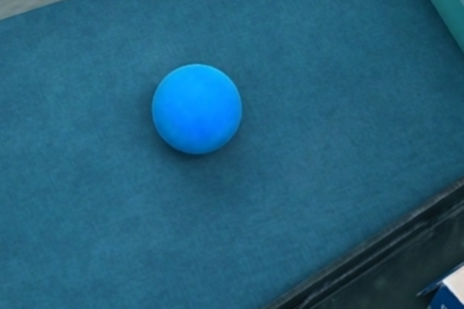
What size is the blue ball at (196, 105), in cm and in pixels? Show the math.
Real size ≈ 6.3 cm
Endpoints: (196, 64), (196, 153)
Size in pixels = 153 - 64 = 89 px
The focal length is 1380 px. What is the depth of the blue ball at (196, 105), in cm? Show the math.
Distance = focal length × real size / size in pixels = 1380 × 6.3 / 89 = 97.7 cm
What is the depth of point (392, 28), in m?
1.049
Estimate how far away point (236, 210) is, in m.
0.972
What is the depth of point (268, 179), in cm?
98.4
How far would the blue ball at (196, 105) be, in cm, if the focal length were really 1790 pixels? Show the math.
Distance = focal length × real size / size in pixels = 1790 × 6.3 / 89 = 126.7 cm
